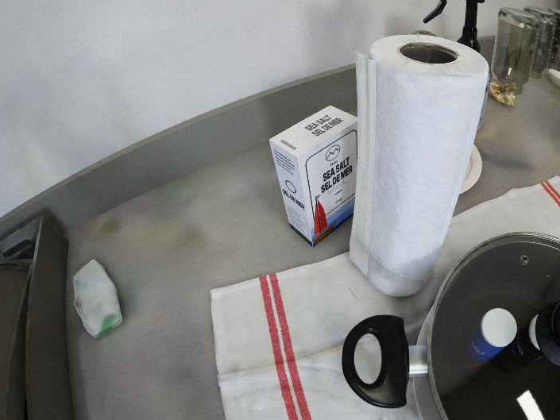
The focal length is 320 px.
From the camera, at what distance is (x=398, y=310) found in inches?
13.79

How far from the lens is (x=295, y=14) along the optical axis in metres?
0.490

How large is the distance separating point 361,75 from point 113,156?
0.482 m

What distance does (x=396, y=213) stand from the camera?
262 millimetres

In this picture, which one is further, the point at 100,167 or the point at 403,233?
the point at 100,167

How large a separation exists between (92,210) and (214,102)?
325mm

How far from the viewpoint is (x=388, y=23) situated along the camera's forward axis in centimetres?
56.1

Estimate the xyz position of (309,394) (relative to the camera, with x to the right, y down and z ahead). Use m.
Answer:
(0.032, 0.200, 0.304)

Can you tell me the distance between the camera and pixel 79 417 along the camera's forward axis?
0.306 metres

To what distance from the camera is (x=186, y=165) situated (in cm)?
59.2

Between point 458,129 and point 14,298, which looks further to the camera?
point 14,298

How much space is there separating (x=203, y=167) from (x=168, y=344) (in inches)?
13.81

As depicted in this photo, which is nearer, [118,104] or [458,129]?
[458,129]

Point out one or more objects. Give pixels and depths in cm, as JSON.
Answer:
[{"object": "glass jar", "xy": [520, 50], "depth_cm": 52.5}, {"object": "glass lid", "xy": [547, 398], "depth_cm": 14.9}, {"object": "white paper towel roll", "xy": [396, 111], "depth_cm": 19.6}]

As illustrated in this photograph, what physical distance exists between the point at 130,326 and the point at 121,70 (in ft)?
1.319

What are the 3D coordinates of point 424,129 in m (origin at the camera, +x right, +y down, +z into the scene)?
(0.096, -0.053, 0.191)

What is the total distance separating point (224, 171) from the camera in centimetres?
58.8

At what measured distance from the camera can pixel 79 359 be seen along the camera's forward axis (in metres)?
0.368
